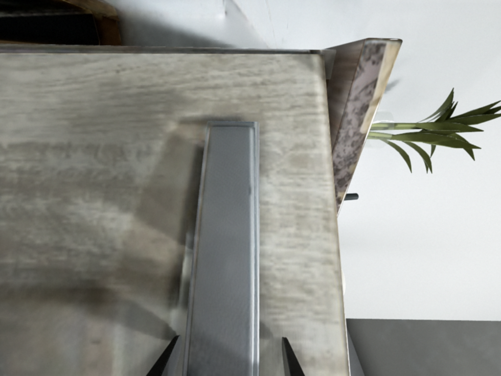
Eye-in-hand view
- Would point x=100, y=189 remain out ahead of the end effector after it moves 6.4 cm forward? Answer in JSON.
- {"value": false}
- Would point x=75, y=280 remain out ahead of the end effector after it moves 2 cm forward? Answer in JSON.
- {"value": false}
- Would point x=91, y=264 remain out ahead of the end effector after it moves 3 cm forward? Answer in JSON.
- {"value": false}
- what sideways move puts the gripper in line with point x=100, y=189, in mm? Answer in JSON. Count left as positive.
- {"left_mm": 61}
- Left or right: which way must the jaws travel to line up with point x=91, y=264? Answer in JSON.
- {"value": "left"}
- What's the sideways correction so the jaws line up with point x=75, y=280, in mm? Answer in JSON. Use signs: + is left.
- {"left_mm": 66}
